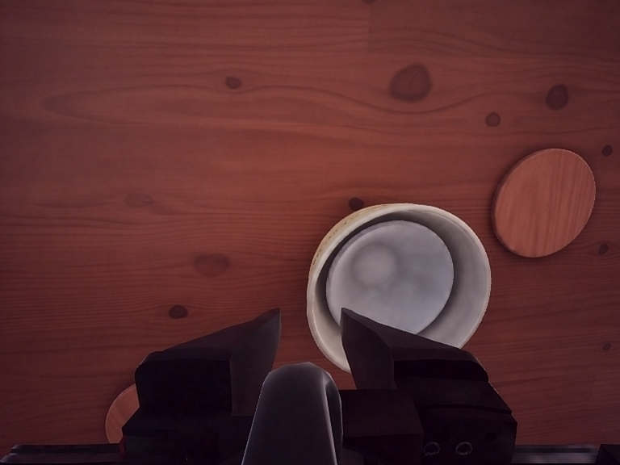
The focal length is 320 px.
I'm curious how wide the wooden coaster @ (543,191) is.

8.8 cm or so.

